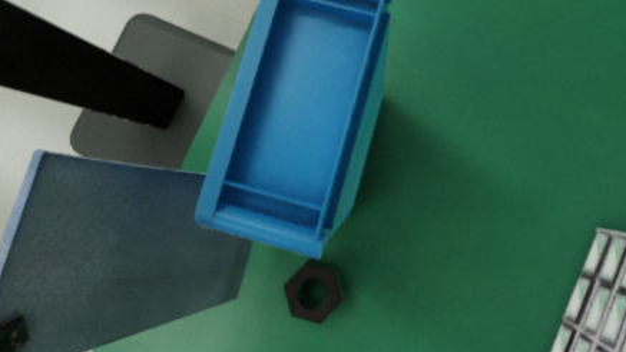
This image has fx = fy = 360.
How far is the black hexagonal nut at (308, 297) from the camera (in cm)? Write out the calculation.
Real span ≈ 10.4 cm
Edge pixels: (292, 315), (336, 266)
Span in pixels = sqrt((336 - 292)^2 + (315 - 266)^2) = 66 px
Distance from the camera = focal length * real span / span in pixels = 360 * 10.4 / 66 = 56.7 cm
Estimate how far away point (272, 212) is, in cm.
29.9
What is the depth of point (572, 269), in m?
0.626
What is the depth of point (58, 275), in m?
0.316
